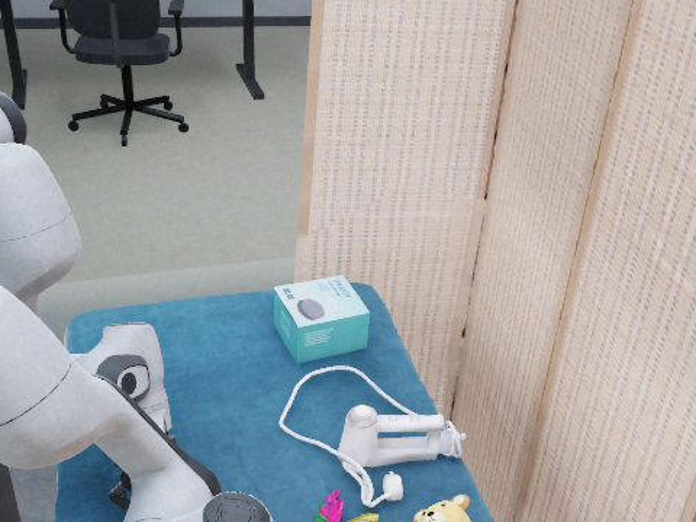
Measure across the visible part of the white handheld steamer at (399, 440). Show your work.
Physical size ≈ 21.7 cm
Opposite edges: (343, 433), (461, 448)
Size in the image = √((461 − 343)² + (448 − 433)²) = 119 px
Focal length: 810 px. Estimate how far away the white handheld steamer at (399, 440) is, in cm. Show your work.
Distance from the camera = focal length × physical size / size in the image = 810 × 21.7 / 119 = 147.7 cm
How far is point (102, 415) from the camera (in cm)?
80.0
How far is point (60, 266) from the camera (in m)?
1.079
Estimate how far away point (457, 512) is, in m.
1.286
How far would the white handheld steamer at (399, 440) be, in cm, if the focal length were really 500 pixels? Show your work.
Distance from the camera = focal length × physical size / size in the image = 500 × 21.7 / 119 = 91.2 cm
